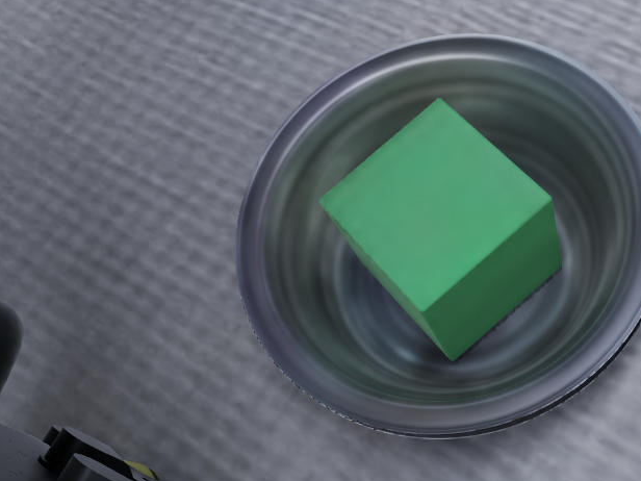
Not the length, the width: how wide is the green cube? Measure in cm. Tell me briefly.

About 6.9 centimeters across.

